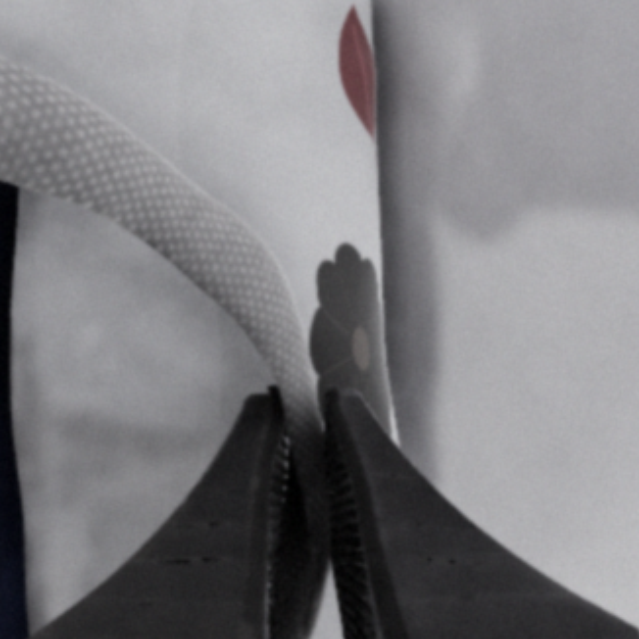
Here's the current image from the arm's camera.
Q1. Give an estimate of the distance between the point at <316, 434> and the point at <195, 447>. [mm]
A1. Approx. 32 millimetres

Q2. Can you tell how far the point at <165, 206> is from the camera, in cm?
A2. Approx. 8.8 centimetres

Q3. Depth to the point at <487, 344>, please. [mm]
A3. Approx. 183 millimetres

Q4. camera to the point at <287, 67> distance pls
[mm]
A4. Approx. 157 millimetres

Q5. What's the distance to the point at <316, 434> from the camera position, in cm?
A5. Approx. 11.0 centimetres

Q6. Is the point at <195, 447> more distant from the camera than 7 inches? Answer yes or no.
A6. No

